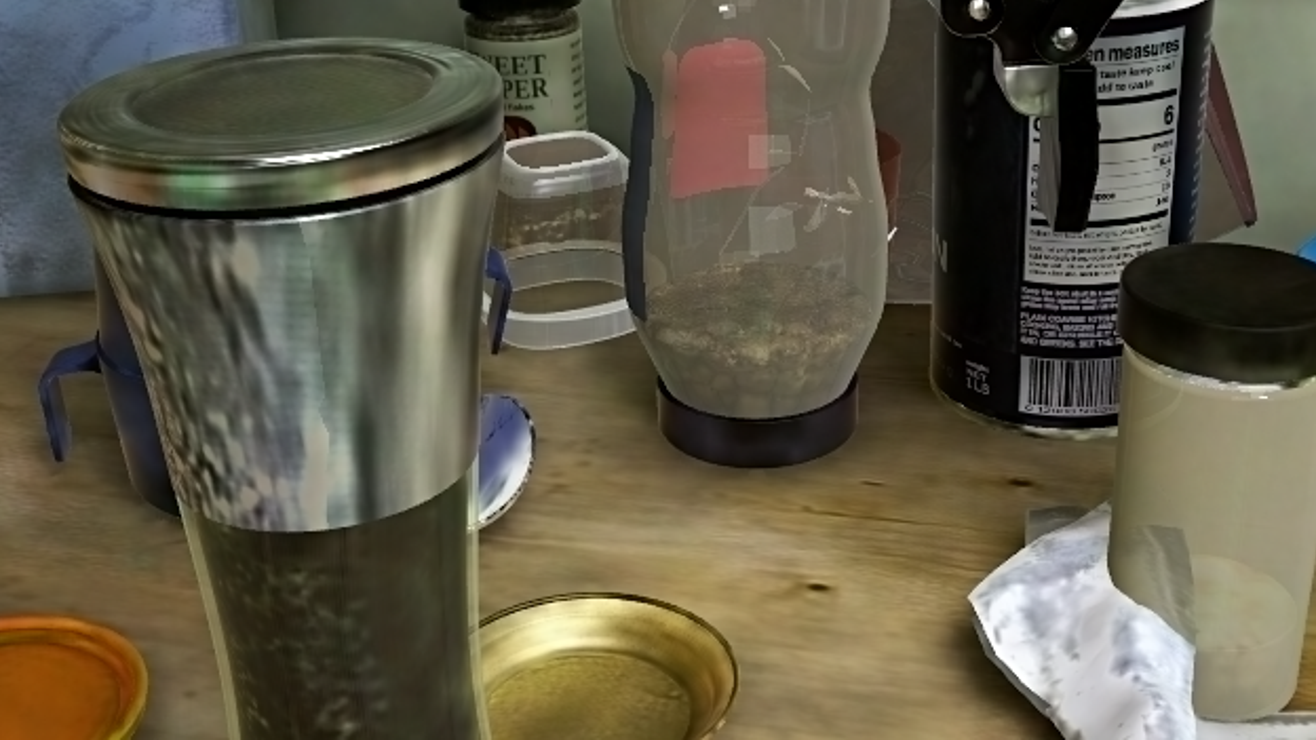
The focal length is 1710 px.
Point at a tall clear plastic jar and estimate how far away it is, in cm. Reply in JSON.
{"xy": [715, 260], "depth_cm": 49.2}
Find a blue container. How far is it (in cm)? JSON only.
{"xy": [121, 393], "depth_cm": 49.6}
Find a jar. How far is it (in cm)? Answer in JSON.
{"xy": [1177, 549], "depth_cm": 38.9}
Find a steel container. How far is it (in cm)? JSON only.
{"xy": [319, 163], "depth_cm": 22.2}
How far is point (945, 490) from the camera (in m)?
0.512
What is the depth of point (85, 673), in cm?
43.1
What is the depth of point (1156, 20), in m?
0.490
